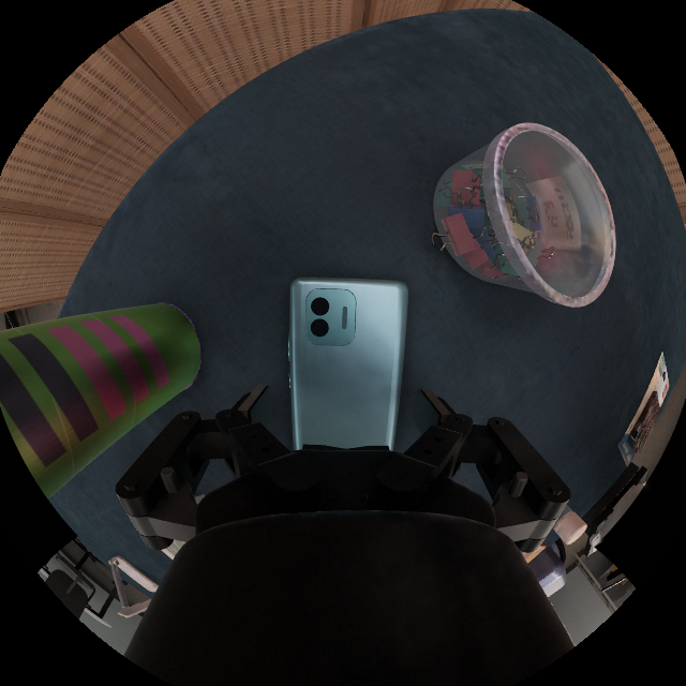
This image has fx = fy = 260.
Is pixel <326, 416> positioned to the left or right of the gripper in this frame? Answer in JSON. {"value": "left"}
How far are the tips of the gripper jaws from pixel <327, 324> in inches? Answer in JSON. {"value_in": 2}
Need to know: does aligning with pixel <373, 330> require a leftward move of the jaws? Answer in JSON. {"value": false}
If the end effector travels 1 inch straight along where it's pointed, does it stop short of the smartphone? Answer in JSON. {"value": false}
